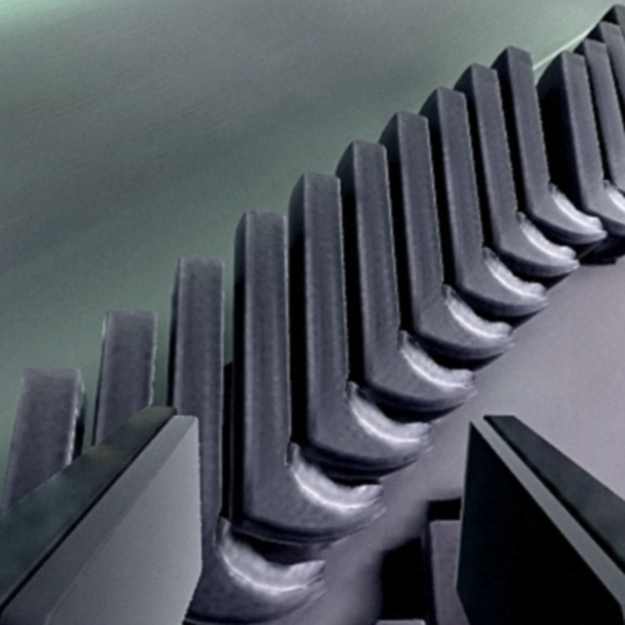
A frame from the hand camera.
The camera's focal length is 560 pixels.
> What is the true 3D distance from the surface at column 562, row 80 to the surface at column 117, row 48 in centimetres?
31.9 cm.
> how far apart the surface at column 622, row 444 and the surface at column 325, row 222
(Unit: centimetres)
12.8 cm.
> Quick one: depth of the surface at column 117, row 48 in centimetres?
43.5 cm.
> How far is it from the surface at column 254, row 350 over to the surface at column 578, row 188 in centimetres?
15.5 cm.
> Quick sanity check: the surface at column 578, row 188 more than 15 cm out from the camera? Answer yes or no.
Yes.
